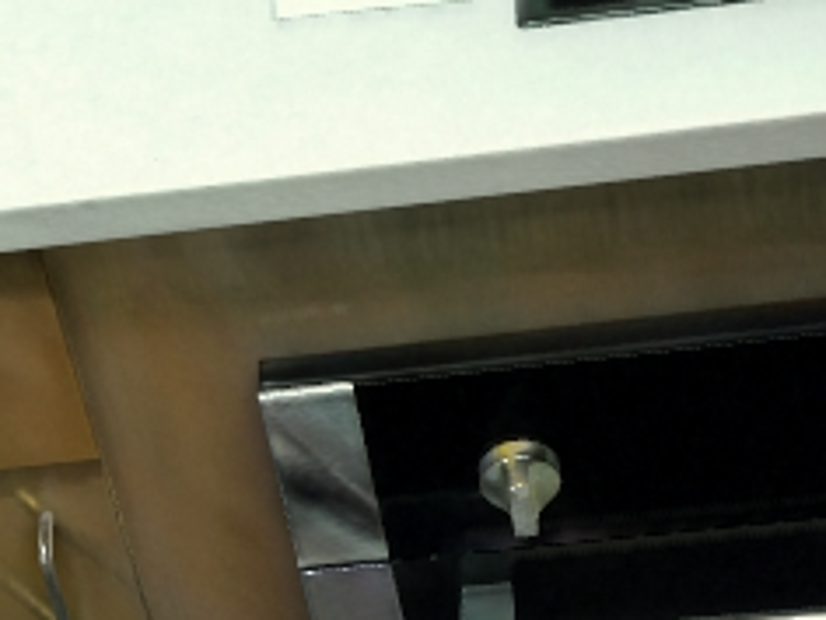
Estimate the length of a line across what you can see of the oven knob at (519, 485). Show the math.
Actual size ≈ 4.7 cm
Edges: (519, 435), (519, 535)
Apparent size = 535 − 435 = 100 px
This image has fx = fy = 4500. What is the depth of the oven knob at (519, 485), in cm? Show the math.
Depth = focal length × actual size ÷ apparent size = 4500 × 4.7 ÷ 100 = 211.5 cm
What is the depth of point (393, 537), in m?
2.168
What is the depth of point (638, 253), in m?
2.054
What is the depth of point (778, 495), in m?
2.126
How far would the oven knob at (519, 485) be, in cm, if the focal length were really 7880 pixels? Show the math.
Depth = focal length × actual size ÷ apparent size = 7880 × 4.7 ÷ 100 = 370.4 cm
